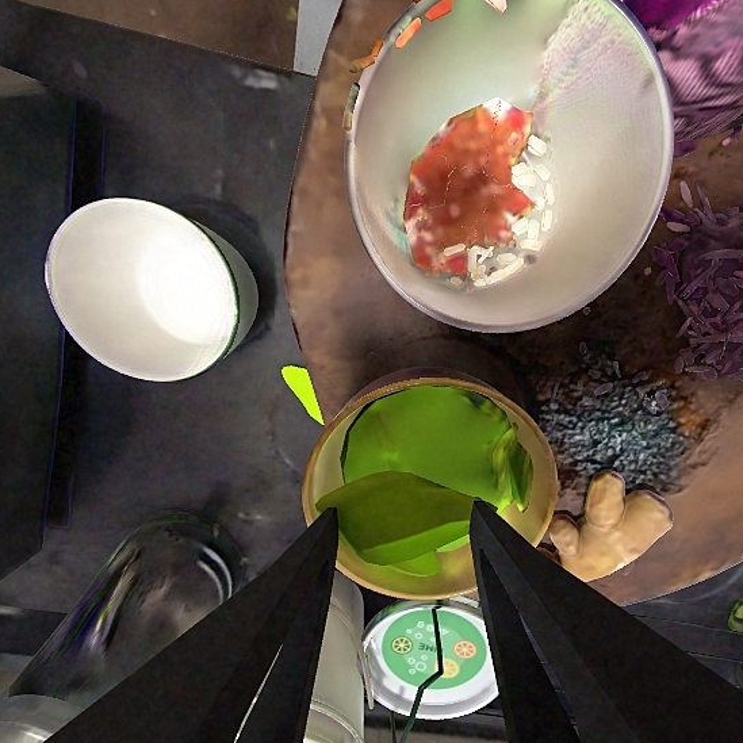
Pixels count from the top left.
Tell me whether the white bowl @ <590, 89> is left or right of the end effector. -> right
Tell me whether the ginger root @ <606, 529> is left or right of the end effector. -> right
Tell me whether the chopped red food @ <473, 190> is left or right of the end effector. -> right
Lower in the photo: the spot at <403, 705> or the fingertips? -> the spot at <403, 705>
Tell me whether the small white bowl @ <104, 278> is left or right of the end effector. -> left
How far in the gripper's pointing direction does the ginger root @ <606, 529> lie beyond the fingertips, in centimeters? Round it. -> 6
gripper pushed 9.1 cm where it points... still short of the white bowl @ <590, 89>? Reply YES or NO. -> NO
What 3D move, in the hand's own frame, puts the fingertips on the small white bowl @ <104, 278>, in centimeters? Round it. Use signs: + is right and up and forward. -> -20, 7, 14
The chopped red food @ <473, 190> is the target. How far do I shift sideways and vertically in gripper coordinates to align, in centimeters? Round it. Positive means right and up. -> 3, 11
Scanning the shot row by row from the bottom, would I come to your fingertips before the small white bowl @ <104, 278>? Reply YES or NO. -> YES
